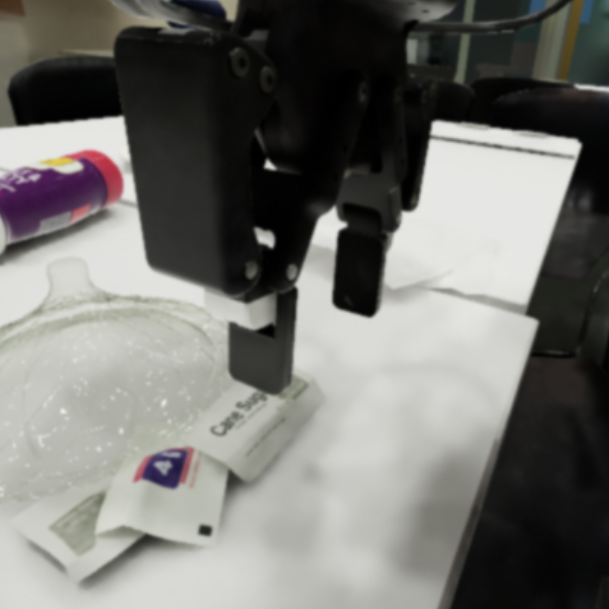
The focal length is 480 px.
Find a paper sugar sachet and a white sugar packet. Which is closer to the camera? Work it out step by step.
Paper sugar sachet: at (257, 425), depth: about 17.9 cm
White sugar packet: at (195, 489), depth: about 15.8 cm
Depths: 15.8 < 17.9
Answer: white sugar packet
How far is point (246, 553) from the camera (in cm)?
14.7
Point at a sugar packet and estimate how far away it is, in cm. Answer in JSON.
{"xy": [73, 532], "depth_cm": 13.9}
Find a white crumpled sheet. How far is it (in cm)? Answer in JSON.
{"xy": [450, 251], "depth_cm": 37.1}
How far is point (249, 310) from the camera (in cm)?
13.1
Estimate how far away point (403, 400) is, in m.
0.22
